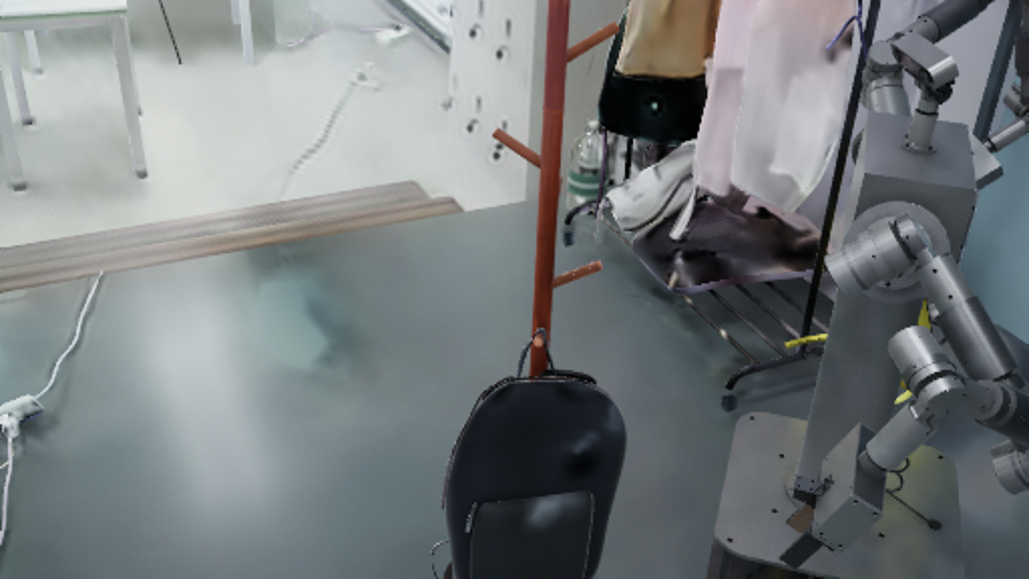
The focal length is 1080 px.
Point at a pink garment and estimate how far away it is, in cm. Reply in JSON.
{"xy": [756, 69], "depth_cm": 280.5}
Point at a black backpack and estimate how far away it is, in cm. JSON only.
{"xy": [511, 455], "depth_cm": 181.8}
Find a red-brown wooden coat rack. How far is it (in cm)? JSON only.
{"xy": [557, 23], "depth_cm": 155.6}
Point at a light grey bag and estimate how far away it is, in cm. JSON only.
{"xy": [630, 218], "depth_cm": 334.1}
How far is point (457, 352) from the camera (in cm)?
322.8
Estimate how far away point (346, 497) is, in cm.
268.0
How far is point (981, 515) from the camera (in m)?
2.711
